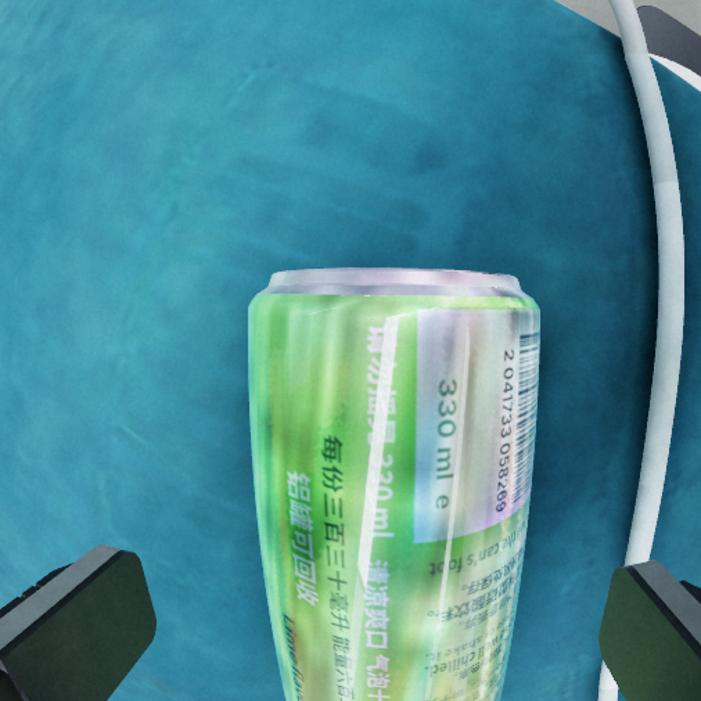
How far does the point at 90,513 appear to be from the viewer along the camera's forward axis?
0.142 meters

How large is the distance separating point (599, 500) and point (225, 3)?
0.198 m

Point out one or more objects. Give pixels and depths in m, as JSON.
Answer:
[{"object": "green can", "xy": [416, 611], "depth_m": 0.065}]

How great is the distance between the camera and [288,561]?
7.3cm

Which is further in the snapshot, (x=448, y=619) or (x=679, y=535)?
(x=679, y=535)

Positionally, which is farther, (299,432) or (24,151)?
(24,151)

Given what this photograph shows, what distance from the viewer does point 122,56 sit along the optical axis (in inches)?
4.81

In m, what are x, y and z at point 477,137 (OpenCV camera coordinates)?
(0.034, -0.057, 0.108)

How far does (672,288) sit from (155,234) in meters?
0.149

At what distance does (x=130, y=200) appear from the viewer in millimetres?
126

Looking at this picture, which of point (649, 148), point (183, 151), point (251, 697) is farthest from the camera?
point (251, 697)

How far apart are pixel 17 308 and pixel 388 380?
0.153m

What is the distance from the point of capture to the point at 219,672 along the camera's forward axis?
0.142 meters

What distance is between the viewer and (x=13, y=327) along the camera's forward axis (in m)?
0.139

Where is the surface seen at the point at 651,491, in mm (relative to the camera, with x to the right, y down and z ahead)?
(83, 43, 103)

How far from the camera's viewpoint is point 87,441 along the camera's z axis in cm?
13.8

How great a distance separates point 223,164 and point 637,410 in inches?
5.51

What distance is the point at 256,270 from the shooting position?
0.121 m
